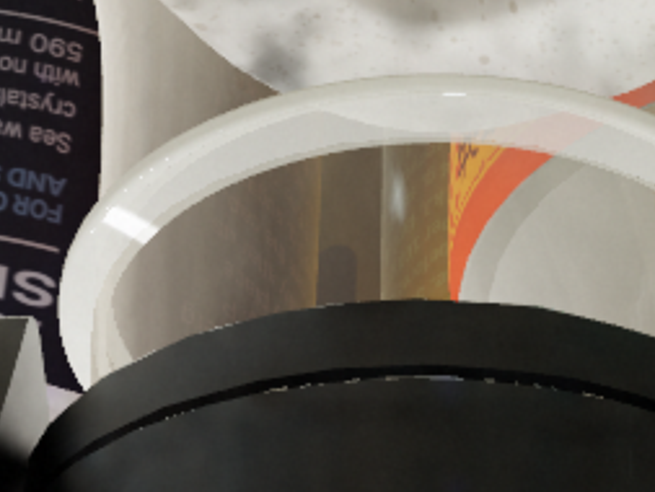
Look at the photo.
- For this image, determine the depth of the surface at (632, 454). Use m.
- Approximately 0.085 metres
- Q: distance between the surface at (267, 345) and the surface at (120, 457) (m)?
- Approximately 0.008 metres
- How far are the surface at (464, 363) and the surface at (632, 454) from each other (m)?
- Approximately 0.008 metres
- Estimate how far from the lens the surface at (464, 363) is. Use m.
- Approximately 0.086 metres
